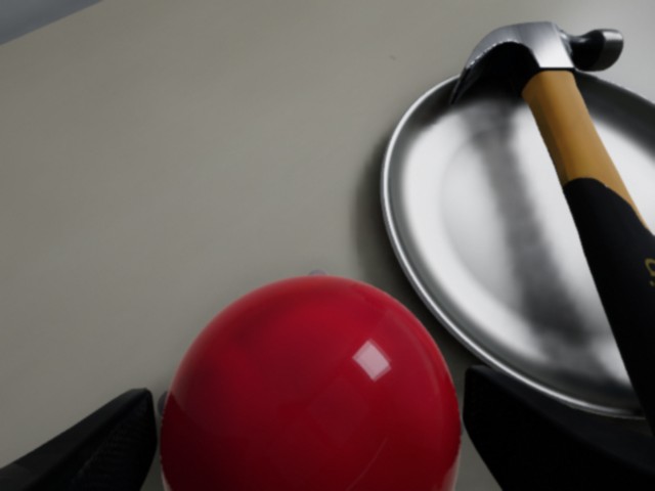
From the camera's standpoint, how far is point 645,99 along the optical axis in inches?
8.59

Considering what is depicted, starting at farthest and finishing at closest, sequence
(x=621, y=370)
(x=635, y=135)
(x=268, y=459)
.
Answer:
1. (x=635, y=135)
2. (x=621, y=370)
3. (x=268, y=459)

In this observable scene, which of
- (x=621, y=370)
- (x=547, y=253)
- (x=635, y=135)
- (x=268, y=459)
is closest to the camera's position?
(x=268, y=459)

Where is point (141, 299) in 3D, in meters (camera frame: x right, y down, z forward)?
(-0.086, 0.025, 0.166)

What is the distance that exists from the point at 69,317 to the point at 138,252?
40mm

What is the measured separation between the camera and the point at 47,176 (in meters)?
0.190

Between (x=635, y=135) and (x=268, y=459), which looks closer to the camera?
(x=268, y=459)

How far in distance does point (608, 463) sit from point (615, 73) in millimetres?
287

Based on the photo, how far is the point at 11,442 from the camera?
0.458ft

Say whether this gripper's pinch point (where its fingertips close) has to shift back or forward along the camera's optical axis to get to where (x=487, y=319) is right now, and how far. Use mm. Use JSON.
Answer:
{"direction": "forward", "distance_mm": 54}

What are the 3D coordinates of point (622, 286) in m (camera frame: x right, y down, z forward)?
(0.120, 0.017, 0.146)

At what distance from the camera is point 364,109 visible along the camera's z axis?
0.222 meters

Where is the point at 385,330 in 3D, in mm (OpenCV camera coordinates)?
(16, 23, 97)

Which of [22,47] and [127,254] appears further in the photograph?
[22,47]

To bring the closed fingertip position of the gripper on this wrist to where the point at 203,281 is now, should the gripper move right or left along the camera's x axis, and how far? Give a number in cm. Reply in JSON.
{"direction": "left", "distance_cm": 5.5}

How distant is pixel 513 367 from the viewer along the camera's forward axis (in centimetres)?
15.0

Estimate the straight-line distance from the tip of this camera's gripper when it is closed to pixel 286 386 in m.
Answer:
0.036

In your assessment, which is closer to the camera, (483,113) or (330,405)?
(330,405)

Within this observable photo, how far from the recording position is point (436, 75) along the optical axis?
239mm

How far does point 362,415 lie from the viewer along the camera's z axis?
0.269 ft

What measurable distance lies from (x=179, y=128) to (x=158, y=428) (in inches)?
6.14

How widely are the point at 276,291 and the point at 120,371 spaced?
94 mm

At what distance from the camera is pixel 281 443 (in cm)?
7.8

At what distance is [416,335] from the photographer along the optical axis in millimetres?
103

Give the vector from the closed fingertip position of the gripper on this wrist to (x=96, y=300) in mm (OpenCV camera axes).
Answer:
(-101, -25, 50)

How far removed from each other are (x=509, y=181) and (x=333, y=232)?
107 millimetres

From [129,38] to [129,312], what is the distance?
7.36 inches
